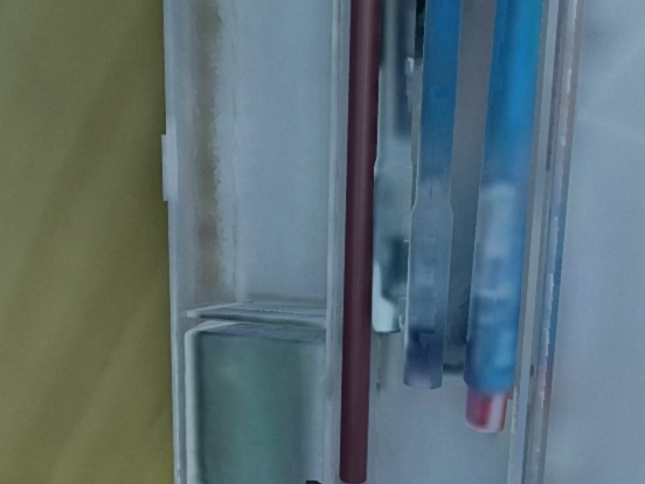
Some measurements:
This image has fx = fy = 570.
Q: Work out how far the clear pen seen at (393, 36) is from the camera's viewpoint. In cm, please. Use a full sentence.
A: The distance from the camera to the clear pen seen at (393, 36) is 13.2 cm.
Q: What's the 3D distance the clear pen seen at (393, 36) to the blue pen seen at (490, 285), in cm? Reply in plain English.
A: Straight-line distance, the clear pen seen at (393, 36) to the blue pen seen at (490, 285): 6.0 cm.
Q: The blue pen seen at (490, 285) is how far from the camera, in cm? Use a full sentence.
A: The z-distance from the camera to the blue pen seen at (490, 285) is 12.9 cm.
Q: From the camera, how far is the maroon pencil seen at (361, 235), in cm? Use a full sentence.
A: Along the camera's viewing axis, the maroon pencil seen at (361, 235) is 13.9 cm out.
